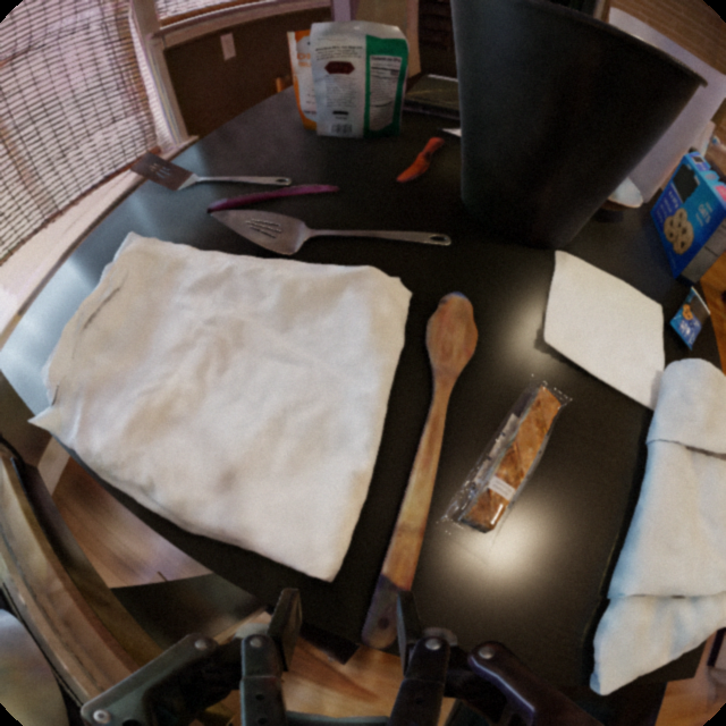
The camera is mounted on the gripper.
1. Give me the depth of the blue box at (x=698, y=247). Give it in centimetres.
Around 30cm.
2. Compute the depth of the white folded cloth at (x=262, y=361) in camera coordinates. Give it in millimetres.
It's 278mm away.
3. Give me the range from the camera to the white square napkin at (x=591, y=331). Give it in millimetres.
It's roughly 301mm from the lens.
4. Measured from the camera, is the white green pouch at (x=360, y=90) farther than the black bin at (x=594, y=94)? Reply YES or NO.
YES.
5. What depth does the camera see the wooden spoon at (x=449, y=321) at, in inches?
The wooden spoon at (x=449, y=321) sits about 12in away.
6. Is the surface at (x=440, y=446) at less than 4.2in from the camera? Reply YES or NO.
NO.
